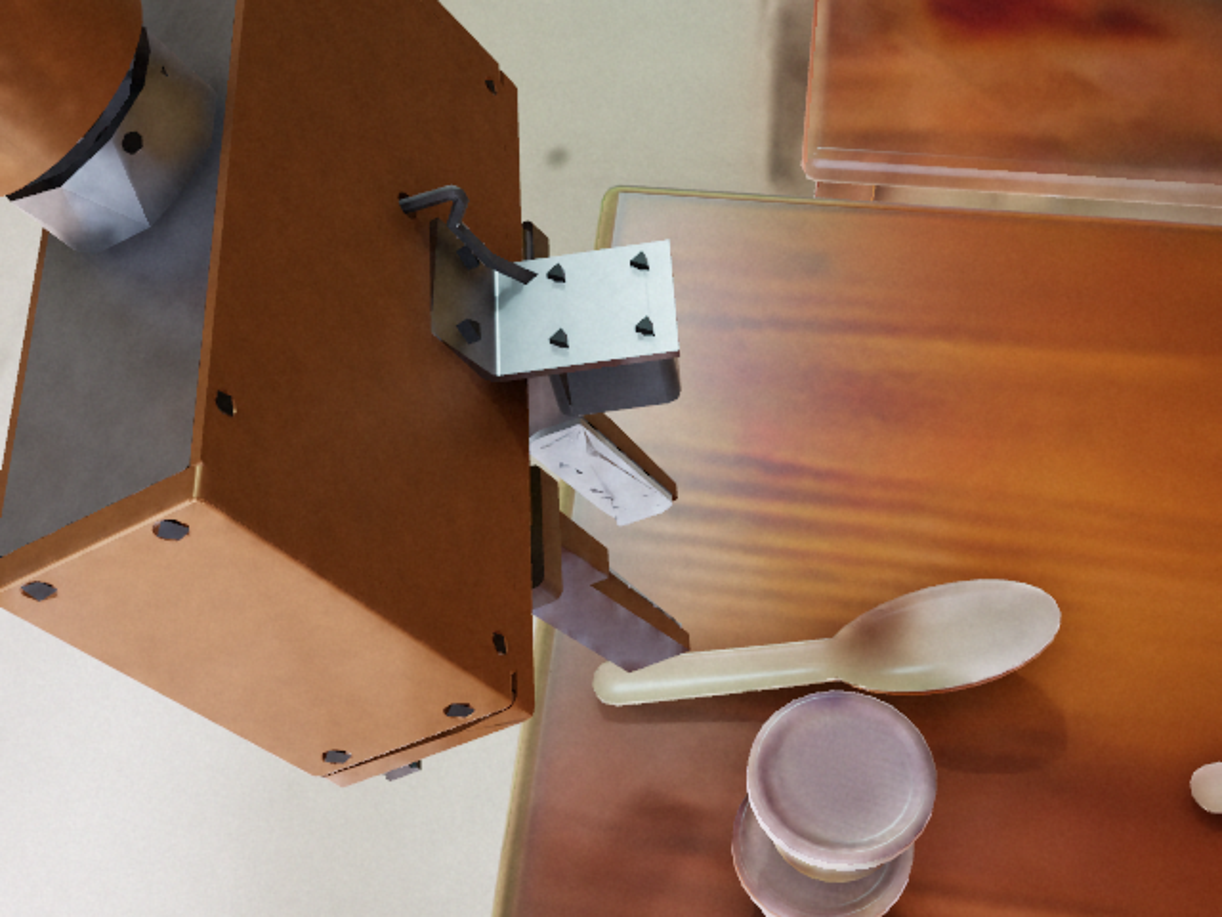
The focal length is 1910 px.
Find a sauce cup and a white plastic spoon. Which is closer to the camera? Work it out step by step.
Sauce cup: pixel (839, 797), depth ≈ 41.4 cm
White plastic spoon: pixel (965, 633), depth ≈ 48.4 cm
Depths: 41.4 < 48.4
Answer: sauce cup
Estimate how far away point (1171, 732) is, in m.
0.475
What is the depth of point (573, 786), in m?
0.471
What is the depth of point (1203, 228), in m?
0.566
